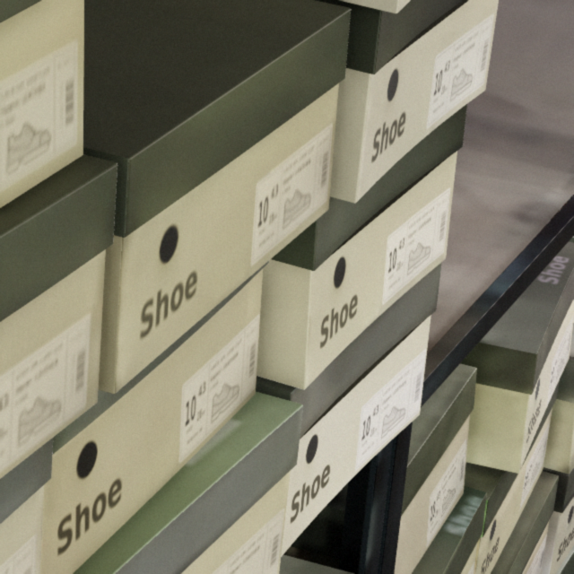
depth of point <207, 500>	1.22 m
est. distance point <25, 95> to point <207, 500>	0.35 m
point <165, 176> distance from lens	1.04 m
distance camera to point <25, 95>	0.94 m
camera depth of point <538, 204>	1.92 m
